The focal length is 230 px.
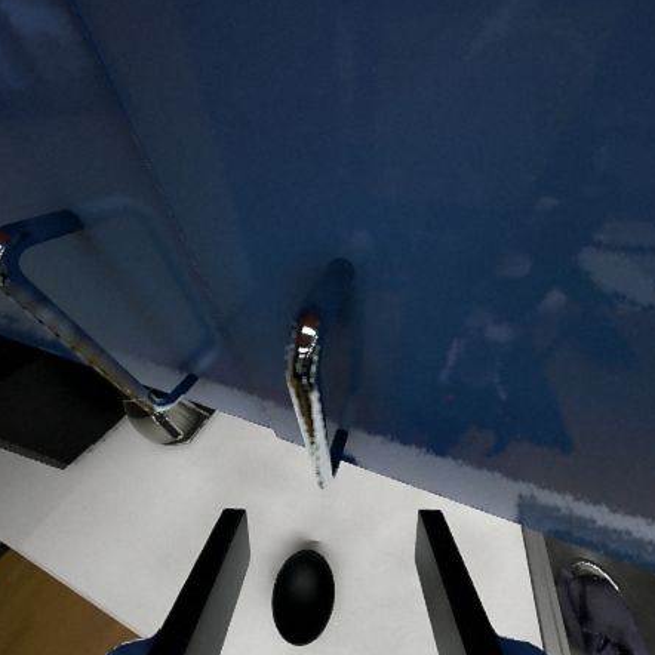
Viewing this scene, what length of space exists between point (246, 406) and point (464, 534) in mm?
703

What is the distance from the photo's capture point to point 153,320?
12.7 centimetres

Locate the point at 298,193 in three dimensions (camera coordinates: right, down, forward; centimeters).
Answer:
(-0.6, -3.0, 5.1)

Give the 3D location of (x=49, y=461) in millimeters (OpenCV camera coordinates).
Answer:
(-710, 342, 654)

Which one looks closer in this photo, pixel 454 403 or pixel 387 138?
pixel 387 138

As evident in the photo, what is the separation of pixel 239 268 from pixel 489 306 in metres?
0.07

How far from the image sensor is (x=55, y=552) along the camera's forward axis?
58.7 centimetres

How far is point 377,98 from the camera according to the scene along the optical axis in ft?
0.12

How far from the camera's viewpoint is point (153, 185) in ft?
0.23

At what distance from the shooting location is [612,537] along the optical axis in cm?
10.5

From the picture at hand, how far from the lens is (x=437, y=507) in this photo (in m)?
0.59

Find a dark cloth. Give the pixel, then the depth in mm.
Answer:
[593, 632], 471 mm

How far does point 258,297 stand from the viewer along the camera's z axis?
0.08 meters

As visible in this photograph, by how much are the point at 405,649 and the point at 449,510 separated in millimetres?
261

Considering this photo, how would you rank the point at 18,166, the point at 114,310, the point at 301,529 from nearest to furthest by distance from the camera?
the point at 18,166 → the point at 114,310 → the point at 301,529

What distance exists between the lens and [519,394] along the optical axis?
0.07 m

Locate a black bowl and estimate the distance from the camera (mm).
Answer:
[311,581], 509 mm

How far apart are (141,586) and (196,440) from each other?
0.30 meters

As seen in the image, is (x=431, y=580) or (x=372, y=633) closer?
(x=431, y=580)
